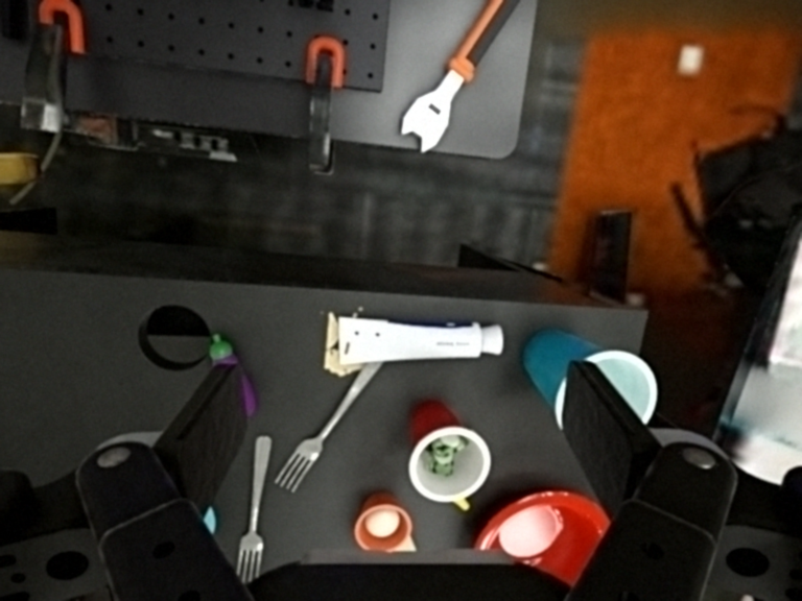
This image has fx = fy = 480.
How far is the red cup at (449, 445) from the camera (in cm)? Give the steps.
Physical span ≈ 9.0 cm
Endpoints: (447, 500), (451, 411)
Span in pixels = √((451 - 447)² + (500 - 411)²) = 89 px
Depth = focal length · physical span / span in pixels = 480 · 9.0 / 89 = 48.5 cm
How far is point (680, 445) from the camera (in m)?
0.086
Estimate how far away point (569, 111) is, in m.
1.229
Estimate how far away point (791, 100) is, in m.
1.301
